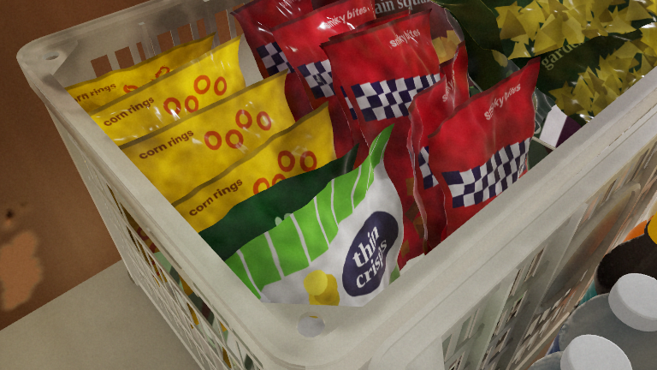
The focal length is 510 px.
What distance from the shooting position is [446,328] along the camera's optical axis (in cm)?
18.5

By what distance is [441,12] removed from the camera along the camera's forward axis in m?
0.481

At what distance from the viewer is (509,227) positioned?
231mm

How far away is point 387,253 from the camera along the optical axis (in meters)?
0.305

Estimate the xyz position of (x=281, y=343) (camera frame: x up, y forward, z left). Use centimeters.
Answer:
(-5.7, 18.2, 1.7)

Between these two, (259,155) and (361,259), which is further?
(259,155)

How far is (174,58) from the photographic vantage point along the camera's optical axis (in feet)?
1.341

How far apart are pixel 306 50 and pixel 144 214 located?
201mm

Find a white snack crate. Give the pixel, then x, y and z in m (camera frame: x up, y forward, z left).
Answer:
(350, 341), at (-0.056, 0.182, -0.008)

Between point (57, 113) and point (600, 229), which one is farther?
point (600, 229)

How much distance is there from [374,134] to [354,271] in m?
0.120

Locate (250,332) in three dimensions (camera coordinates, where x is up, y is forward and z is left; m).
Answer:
(-0.054, 0.185, 0.029)

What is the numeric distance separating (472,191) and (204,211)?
16.4 centimetres

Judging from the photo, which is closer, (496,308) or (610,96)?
(496,308)

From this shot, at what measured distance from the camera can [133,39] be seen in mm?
382

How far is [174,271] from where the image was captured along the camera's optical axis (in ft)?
1.350

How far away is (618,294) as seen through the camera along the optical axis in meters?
0.271

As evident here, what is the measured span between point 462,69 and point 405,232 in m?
0.129
